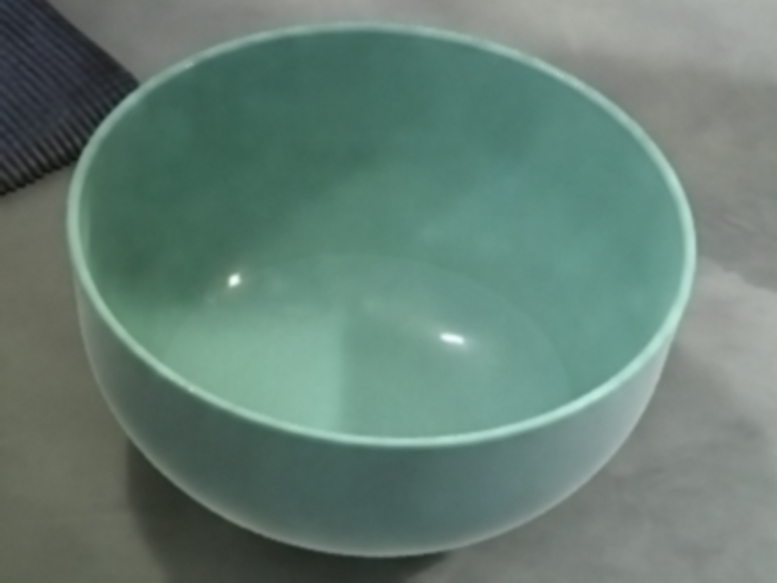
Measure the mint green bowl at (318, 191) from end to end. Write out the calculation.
Physical size ≈ 14.8 cm
Opposite edges: (75, 289), (689, 289)
Apparent size = 689 − 75 = 614 px
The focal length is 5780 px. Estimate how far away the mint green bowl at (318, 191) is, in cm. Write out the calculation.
Depth = focal length × physical size / apparent size = 5780 × 14.8 / 614 = 139.3 cm
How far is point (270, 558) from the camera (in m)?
1.40
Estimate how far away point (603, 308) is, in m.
1.44
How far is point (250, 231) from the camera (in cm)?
144.8
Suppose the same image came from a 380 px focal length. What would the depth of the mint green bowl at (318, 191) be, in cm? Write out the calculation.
Depth = focal length × physical size / apparent size = 380 × 14.8 / 614 = 9.2 cm
